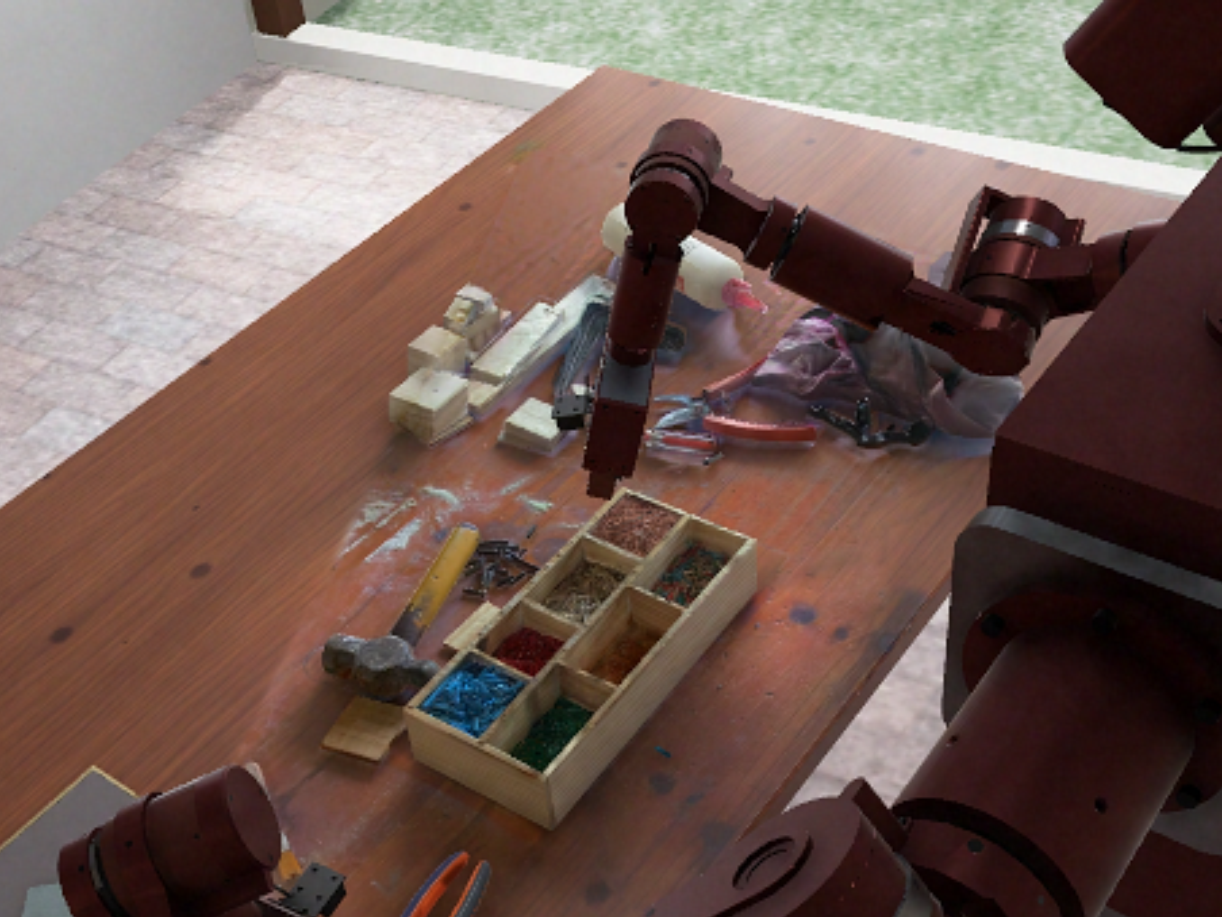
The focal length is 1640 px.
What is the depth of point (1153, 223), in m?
1.22
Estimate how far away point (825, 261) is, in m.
1.25
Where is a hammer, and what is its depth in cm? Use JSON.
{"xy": [374, 655], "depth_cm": 140.1}
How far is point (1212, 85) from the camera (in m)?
0.69
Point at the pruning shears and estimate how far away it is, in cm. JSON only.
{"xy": [720, 390], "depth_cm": 166.9}
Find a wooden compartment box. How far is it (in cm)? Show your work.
Pixel: (631, 707)
Edges: (519, 592), (654, 708)
Apparent size = √((654 - 519)² + (708 - 592)²) = 178 px
True size ≈ 15.3 cm
Distance = focal length · true size / apparent size = 1640 · 15.3 / 178 = 141.0 cm
